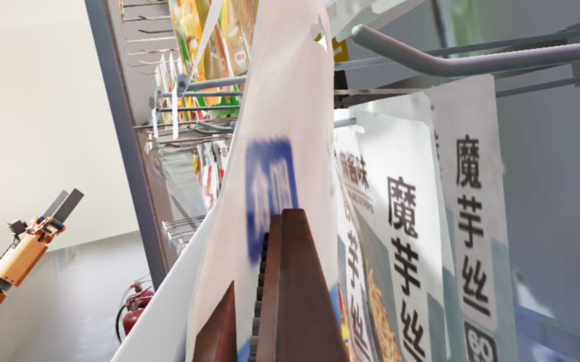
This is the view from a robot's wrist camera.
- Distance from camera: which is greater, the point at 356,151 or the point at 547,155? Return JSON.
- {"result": "point at 547,155"}
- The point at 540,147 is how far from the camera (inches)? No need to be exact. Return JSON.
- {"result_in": 21}
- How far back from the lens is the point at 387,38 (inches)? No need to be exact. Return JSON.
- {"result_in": 5}
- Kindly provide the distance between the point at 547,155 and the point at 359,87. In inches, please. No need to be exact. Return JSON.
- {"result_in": 17}
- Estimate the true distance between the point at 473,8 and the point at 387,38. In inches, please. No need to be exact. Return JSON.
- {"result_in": 20}
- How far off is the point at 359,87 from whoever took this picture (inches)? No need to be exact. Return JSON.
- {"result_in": 35}
